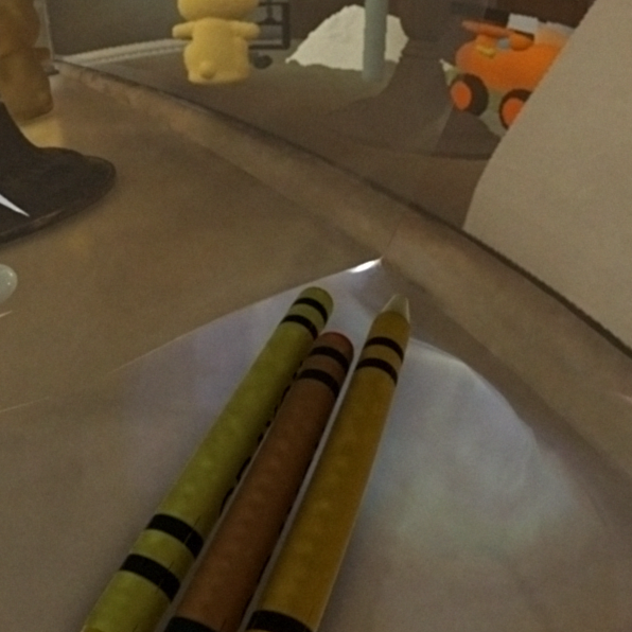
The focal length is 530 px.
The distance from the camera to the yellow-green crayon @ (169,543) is 6 centimeters.
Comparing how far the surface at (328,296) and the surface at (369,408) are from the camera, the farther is the surface at (328,296).
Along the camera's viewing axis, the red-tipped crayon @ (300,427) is 7 centimeters out.
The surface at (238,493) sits 6 centimeters from the camera.
